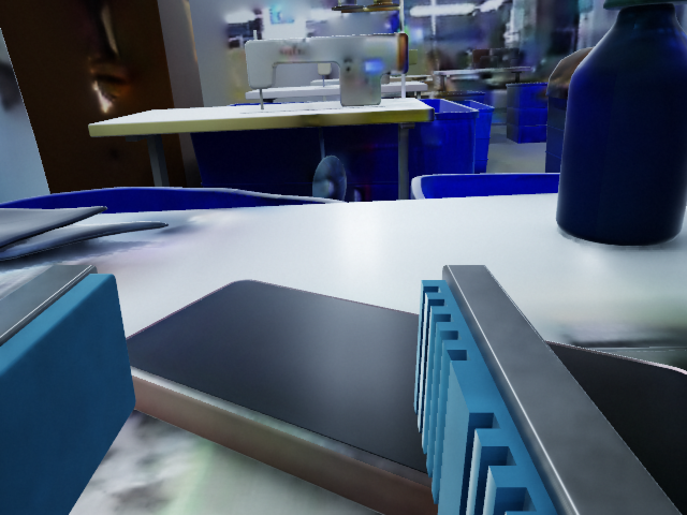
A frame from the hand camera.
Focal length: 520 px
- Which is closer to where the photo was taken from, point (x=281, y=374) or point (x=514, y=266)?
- Point (x=281, y=374), by the look of it.
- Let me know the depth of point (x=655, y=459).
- It's about 115 millimeters away.
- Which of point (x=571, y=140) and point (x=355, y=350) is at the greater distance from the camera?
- Point (x=571, y=140), I'd say.
